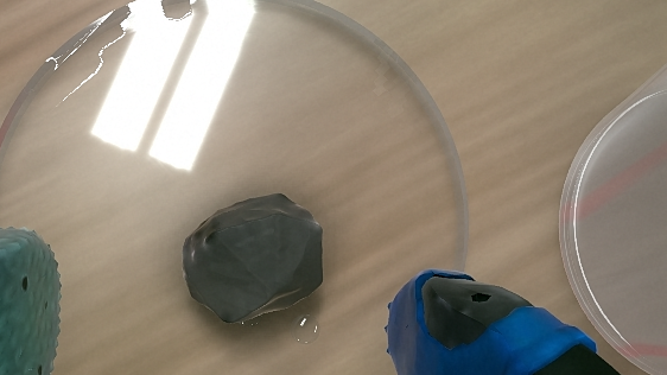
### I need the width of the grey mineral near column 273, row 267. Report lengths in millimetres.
27 mm.

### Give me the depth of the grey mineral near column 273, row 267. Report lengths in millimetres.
156 mm.

